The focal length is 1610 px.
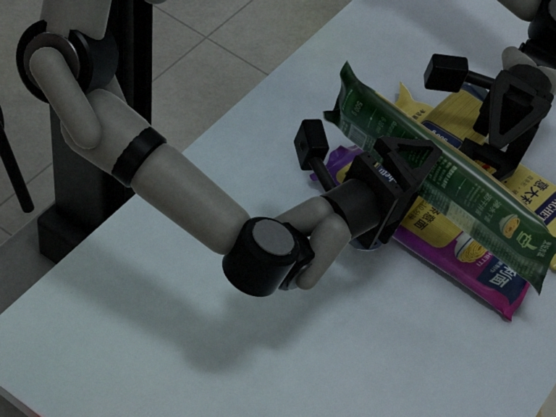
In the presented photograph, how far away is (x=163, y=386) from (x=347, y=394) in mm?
196

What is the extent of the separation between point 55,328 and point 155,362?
0.117 metres

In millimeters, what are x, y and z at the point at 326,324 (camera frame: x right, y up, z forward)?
(53, -129, 1781)

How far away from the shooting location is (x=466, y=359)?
1.764m

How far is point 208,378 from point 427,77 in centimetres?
42.2

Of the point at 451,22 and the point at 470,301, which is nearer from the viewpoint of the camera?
the point at 470,301

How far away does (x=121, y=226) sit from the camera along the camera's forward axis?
72.86 inches

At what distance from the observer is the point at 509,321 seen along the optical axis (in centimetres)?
180.1

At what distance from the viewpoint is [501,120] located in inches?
72.06

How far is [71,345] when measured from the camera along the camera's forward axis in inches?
68.51

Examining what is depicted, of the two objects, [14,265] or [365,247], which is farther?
[14,265]

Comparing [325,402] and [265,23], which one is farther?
[265,23]

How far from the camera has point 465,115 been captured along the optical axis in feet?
6.298

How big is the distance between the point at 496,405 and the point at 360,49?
0.550 metres

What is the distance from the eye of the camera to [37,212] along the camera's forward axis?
110.59 inches

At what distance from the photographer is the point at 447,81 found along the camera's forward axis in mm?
1818

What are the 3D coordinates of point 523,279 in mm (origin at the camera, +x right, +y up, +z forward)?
(278, -80, 1824)

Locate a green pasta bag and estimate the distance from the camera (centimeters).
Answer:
(460, 192), 172.5 centimeters
